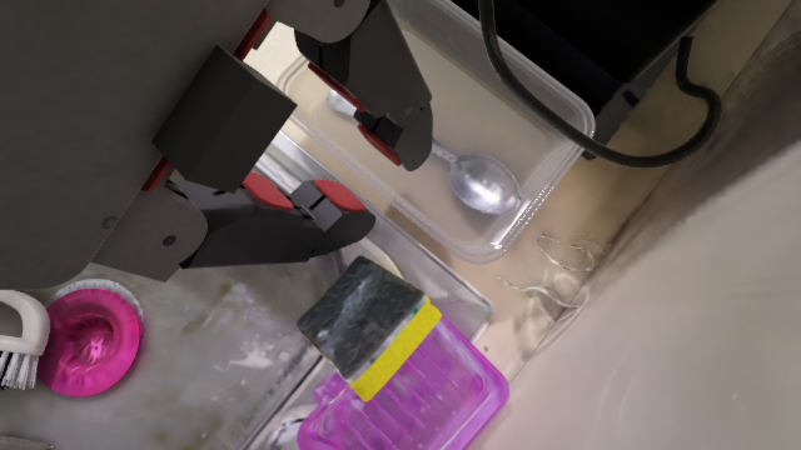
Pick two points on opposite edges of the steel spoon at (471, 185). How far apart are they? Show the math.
Physical size ~ 4.3 cm
Edge pixels: (468, 204), (478, 153)
Size in pixels = sqrt((478 - 468)**2 + (204 - 153)**2) = 52 px
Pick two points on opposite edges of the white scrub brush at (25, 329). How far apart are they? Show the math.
Physical size ~ 9.2 cm
Edge pixels: (25, 294), (25, 389)
Size in pixels = 389 - 294 = 95 px
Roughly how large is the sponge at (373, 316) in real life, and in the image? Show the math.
Physical size ~ 6.8 cm
Edge pixels: (330, 363), (407, 281)
Size in pixels = sqrt((407 - 330)**2 + (363 - 281)**2) = 112 px
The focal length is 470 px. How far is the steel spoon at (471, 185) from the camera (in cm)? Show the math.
Distance = focal length * physical size / size in pixels = 470 * 4.3 / 52 = 38.9 cm
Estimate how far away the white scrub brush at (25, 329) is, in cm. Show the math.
Distance = focal length * physical size / size in pixels = 470 * 9.2 / 95 = 45.5 cm
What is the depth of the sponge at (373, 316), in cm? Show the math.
Distance = focal length * physical size / size in pixels = 470 * 6.8 / 112 = 28.5 cm
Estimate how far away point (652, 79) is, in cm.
40.2
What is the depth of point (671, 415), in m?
0.17
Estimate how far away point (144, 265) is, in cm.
19.8
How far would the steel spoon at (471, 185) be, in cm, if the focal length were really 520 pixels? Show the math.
Distance = focal length * physical size / size in pixels = 520 * 4.3 / 52 = 43.0 cm
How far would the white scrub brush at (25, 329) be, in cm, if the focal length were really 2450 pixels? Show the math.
Distance = focal length * physical size / size in pixels = 2450 * 9.2 / 95 = 237.3 cm
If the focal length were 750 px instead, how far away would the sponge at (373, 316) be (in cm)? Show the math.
Distance = focal length * physical size / size in pixels = 750 * 6.8 / 112 = 45.5 cm
